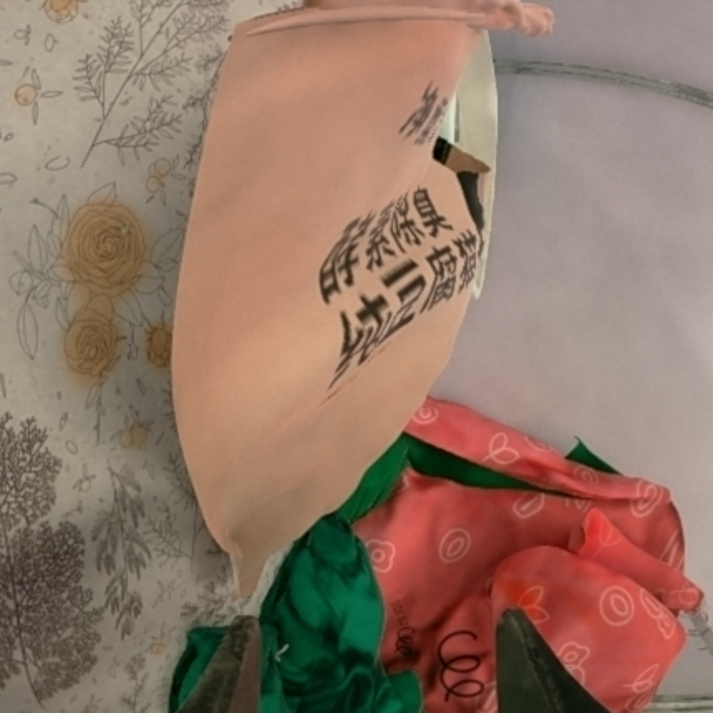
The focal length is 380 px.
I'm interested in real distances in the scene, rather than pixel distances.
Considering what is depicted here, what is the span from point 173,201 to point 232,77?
16.7 cm

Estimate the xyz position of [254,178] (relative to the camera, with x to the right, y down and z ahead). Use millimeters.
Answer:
(-10, -19, 36)

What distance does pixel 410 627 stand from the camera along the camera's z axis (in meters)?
0.390

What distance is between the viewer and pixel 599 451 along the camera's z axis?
46.8 centimetres

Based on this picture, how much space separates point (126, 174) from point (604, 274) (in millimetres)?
632

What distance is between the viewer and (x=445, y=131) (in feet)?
0.819

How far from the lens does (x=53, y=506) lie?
0.383ft

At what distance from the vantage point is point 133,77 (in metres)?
0.119

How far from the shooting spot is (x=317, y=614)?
0.262m

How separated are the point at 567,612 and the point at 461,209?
0.377 metres

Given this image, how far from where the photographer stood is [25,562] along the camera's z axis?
10.0 cm

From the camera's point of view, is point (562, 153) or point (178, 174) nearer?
point (178, 174)

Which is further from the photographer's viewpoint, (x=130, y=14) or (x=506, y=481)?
(x=506, y=481)

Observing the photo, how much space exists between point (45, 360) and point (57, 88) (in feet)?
0.361

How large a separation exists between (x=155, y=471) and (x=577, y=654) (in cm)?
41.9

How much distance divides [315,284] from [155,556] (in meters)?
0.184

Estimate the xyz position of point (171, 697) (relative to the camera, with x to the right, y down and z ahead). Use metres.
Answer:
(-0.132, 0.238, 0.168)

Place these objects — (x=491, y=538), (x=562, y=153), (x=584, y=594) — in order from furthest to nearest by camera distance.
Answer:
(x=562, y=153) → (x=491, y=538) → (x=584, y=594)

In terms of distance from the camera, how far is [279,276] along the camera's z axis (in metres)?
0.061

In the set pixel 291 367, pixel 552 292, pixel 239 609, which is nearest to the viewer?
pixel 291 367

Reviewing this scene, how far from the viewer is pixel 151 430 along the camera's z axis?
0.554 ft

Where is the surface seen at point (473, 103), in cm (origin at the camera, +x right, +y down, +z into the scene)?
(21.9, -47.9, 58.8)

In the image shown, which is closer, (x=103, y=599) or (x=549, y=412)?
(x=103, y=599)
